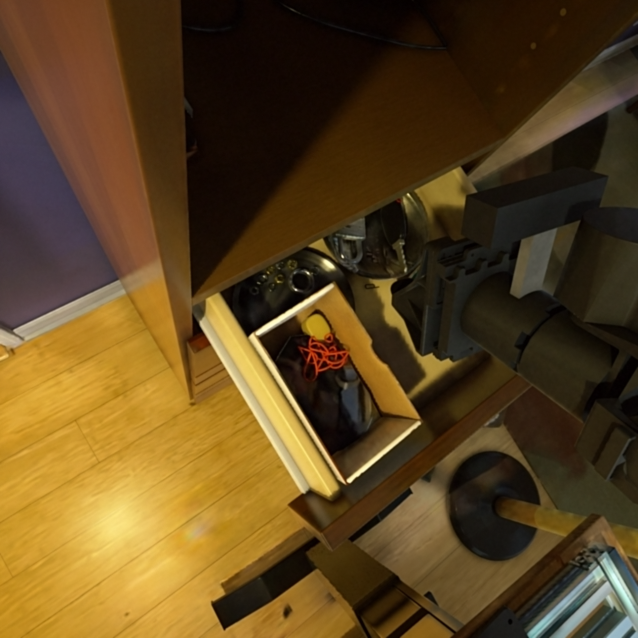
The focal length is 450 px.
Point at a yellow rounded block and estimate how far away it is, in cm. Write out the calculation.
Location: (310, 328)
Endpoints: (308, 317), (322, 340)
Apparent size = sqrt((322 - 308)**2 + (340 - 317)**2) = 27 px
Actual size ~ 2.6 cm
Depth = focal length * actual size / apparent size = 450 * 2.6 / 27 = 43.3 cm
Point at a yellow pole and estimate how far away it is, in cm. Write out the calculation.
Location: (500, 494)
Endpoints: (473, 553), (533, 479)
Apparent size = sqrt((533 - 473)**2 + (553 - 479)**2) = 95 px
Actual size ~ 32.7 cm
Depth = focal length * actual size / apparent size = 450 * 32.7 / 95 = 154.9 cm
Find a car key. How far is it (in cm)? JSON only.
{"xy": [396, 236], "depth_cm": 47.9}
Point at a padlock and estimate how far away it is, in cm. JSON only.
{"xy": [357, 227], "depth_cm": 48.5}
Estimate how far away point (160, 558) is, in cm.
124.0
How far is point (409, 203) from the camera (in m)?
0.508
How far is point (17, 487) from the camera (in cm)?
119.4
